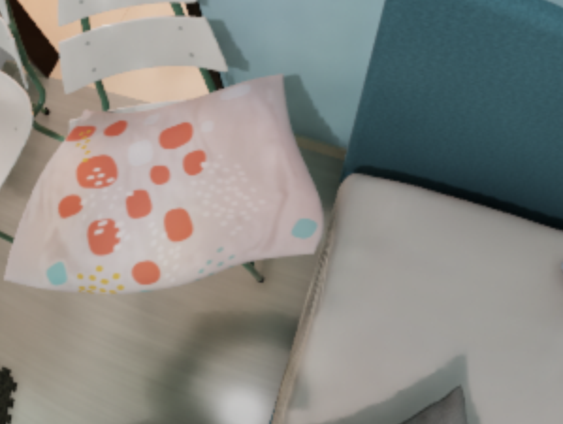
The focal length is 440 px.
distance from camera to the pink patterned pillow at (112, 168)? Round it. about 0.8 m
Guess how far the spot at pixel (40, 302) is from the lens. Round it. about 1.3 m
Give me the range from the camera to the spot at pixel (479, 236). Round it. about 0.9 m
Does the spot at pixel (219, 375) appear closer to the camera than the spot at pixel (181, 168) in this picture? (Y/N) N
From where the camera is, is the spot at pixel (264, 360) the more distant one compared to the spot at pixel (23, 163)? (Y/N) N
depth from camera for the spot at pixel (292, 332)
Round it. about 1.3 m
How much is the distance from the spot at pixel (219, 375) to the pink patterned pillow at (112, 168)? Round it. about 0.7 m
